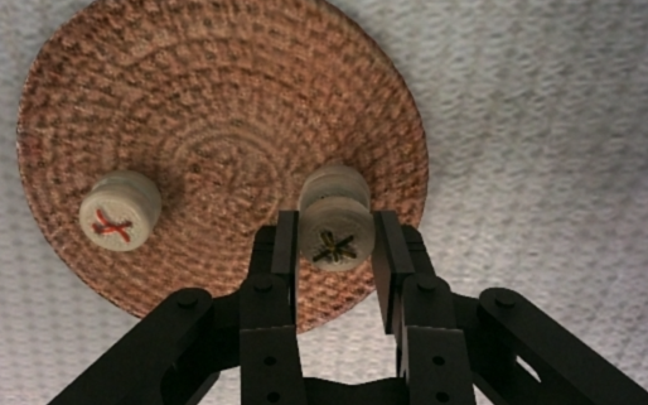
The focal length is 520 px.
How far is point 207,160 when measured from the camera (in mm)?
195

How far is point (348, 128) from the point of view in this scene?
190 millimetres

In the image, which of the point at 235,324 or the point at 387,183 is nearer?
the point at 235,324

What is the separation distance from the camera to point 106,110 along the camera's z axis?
7.24 inches

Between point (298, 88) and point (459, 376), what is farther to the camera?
point (298, 88)

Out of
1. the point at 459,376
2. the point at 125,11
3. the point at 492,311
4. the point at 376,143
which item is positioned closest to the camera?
the point at 459,376

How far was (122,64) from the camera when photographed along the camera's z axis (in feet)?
0.578

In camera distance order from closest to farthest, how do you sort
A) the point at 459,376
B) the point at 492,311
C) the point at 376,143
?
the point at 459,376
the point at 492,311
the point at 376,143

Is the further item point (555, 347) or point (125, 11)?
point (125, 11)

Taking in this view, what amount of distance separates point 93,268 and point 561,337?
7.07 inches

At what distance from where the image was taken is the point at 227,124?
188 millimetres

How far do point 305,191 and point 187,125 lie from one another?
5.0 cm

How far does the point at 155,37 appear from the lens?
0.172m

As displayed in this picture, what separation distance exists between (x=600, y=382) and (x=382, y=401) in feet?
0.147

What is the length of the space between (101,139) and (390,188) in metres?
0.110

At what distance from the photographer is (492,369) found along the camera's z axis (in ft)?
0.432

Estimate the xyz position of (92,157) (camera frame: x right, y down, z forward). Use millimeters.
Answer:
(-87, -17, 193)

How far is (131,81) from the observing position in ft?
0.587

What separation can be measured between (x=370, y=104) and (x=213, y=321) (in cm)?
9.7

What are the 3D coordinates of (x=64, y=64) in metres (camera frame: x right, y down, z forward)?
(-0.089, -0.047, 0.176)

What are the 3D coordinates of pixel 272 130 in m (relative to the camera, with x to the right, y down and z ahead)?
(-0.019, -0.026, 0.189)

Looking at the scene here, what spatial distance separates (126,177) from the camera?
18.9 centimetres

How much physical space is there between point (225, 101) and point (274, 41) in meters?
0.028
